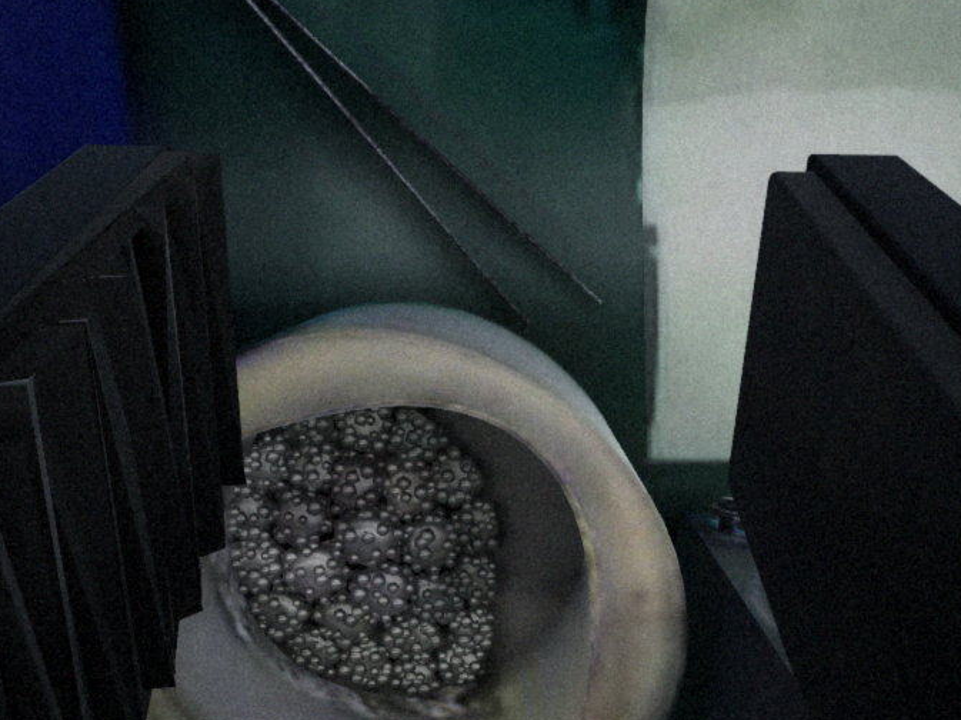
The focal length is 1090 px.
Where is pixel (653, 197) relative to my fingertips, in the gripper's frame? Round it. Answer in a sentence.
Shift 3 centimetres to the right, 4 centimetres down and 14 centimetres forward.

